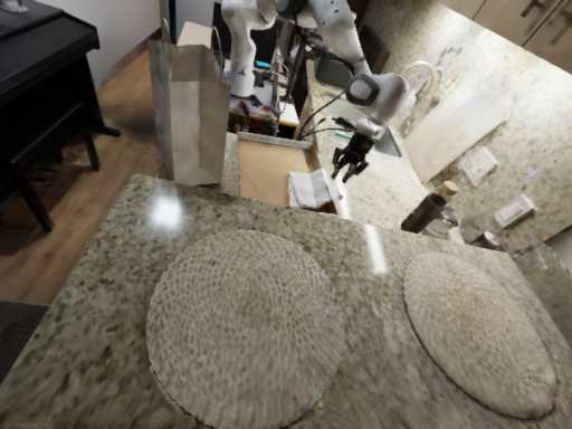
Q: the camera and pixel [40, 305] less than 71 cm apart?
A: no
Q: what depth is the round woven placemat seen at [458, 329] at
No need to be exact.
A: Approximately 62 cm.
Q: Checking: how far is the cutting board seen at [451, 140] from my camera right now? No need to be exact.
A: Looks like 116 cm.
Q: Determine whether the white napkin seen at [313, 196] is located at a distance greater than 40 cm from the camera.
A: yes
